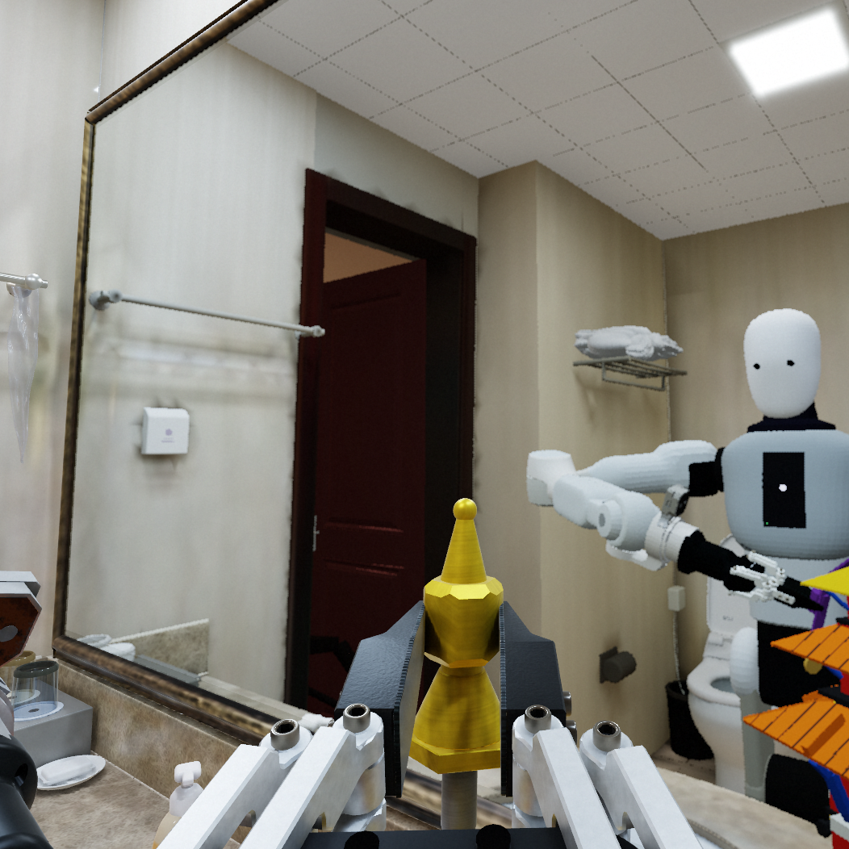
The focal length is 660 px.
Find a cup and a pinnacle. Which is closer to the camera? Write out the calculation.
Cup: pixel (31, 696), depth ≈ 113.7 cm
Pinnacle: pixel (463, 591), depth ≈ 18.0 cm
Compare the depths: 18.0 < 113.7
Answer: pinnacle
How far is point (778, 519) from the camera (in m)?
0.52
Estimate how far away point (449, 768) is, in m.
0.17
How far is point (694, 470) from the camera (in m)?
0.56
